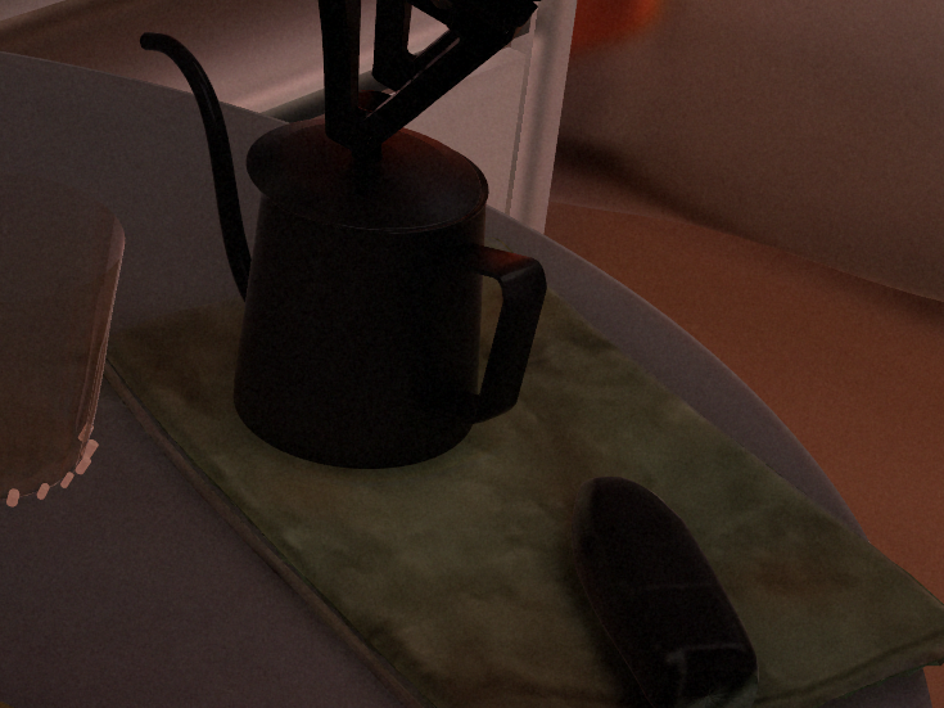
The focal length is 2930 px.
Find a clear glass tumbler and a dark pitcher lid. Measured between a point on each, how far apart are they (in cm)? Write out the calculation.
Clear glass tumbler: at (9, 280), depth ≈ 94.3 cm
Dark pitcher lid: at (374, 198), depth ≈ 90.2 cm
Difference in the image plane ≈ 12.3 cm
Depth difference = 94.3 − 90.2 = 4.1 cm
Total distance = √(difference in the image plane² + depth difference²) = √(12.3² + 4.1²) = 13.0 cm
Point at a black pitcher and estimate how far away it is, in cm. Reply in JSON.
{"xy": [320, 361], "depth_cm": 91.7}
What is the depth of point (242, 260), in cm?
98.5
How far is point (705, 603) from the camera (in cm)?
85.4
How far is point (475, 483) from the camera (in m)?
0.937
